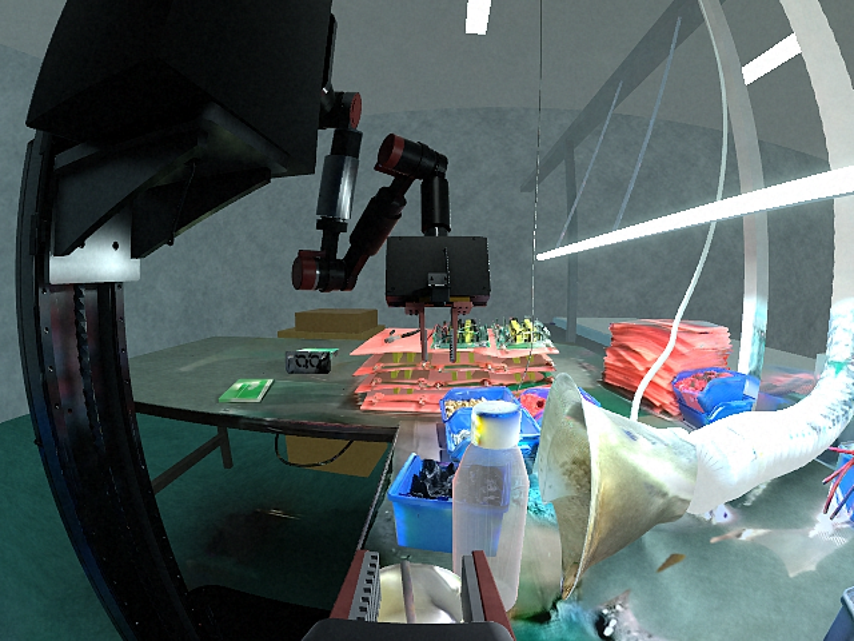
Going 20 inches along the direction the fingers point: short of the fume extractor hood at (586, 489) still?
no
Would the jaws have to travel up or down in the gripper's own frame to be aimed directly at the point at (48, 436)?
down
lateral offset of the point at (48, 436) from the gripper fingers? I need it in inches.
16.1 inches to the left
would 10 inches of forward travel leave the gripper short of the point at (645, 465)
no
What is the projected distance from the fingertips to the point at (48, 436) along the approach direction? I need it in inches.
6.1 inches
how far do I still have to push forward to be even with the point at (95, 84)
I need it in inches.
1.8 inches
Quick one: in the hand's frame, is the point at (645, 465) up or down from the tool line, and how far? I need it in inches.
1.6 inches down
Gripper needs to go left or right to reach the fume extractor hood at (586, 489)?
right
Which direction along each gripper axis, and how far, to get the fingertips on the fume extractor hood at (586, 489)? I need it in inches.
7.1 inches to the right, 4.4 inches down, 10.6 inches forward
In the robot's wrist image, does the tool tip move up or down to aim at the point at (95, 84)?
up
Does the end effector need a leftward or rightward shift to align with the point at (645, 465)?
right
